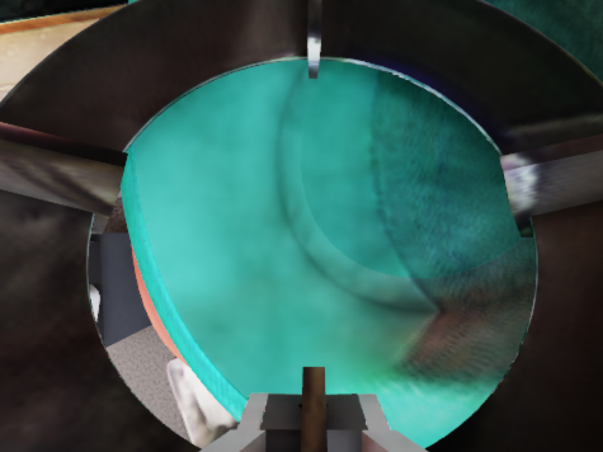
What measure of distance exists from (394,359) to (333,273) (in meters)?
0.074

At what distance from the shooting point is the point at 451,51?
141mm

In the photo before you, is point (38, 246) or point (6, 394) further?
point (38, 246)

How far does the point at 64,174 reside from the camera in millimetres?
99

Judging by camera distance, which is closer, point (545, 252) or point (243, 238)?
point (545, 252)

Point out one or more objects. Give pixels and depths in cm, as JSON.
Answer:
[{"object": "pan support", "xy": [12, 203], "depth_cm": 10.9}]

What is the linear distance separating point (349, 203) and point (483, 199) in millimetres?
82

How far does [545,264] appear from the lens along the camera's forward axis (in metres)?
0.108

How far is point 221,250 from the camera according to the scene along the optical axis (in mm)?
192

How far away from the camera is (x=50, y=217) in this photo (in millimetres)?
115

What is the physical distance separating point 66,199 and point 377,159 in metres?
0.166

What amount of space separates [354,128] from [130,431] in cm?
19.4

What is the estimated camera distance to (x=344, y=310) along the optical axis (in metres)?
0.201

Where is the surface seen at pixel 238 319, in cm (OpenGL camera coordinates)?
(-3.5, -5.3, -17.0)

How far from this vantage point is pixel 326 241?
221mm

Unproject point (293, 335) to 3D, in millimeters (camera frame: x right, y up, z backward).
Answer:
(-3, -65, -176)

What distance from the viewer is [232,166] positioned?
213 mm

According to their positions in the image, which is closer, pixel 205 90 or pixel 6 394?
pixel 6 394
